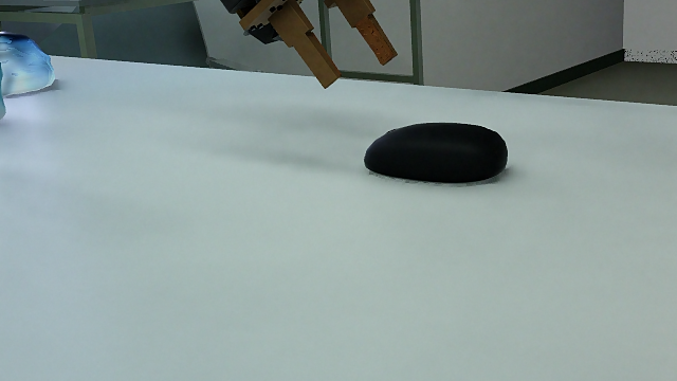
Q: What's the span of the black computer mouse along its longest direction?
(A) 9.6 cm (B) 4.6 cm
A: A
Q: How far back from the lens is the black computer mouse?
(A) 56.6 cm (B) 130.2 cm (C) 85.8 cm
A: A
